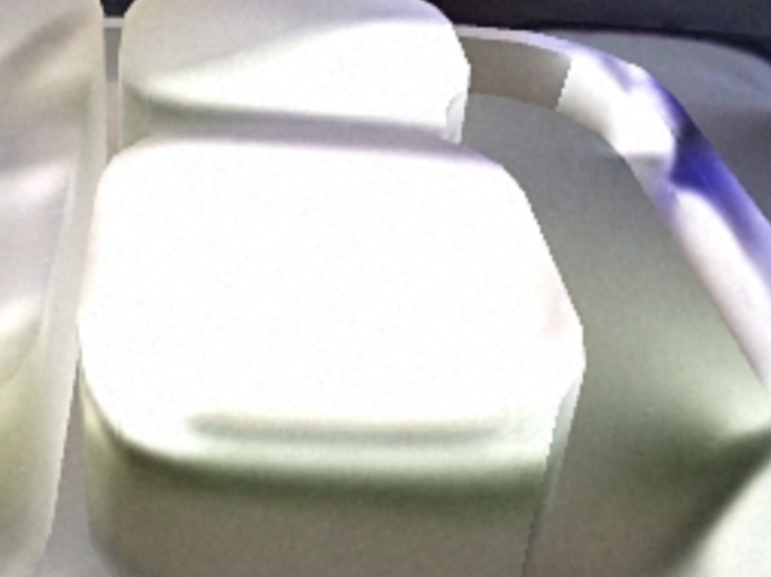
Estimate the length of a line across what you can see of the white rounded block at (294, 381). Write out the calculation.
True size ≈ 5.6 cm
Edge pixels: (78, 381), (582, 381)
Size in pixels = 582 - 78 = 504 px
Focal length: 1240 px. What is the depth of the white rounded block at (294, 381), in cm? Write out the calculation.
Depth = focal length · true size / size in pixels = 1240 · 5.6 / 504 = 13.8 cm
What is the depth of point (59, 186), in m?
0.17
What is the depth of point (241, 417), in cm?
13.1
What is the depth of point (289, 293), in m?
0.15
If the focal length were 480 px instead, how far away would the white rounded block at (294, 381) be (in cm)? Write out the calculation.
Depth = focal length · true size / size in pixels = 480 · 5.6 / 504 = 5.3 cm
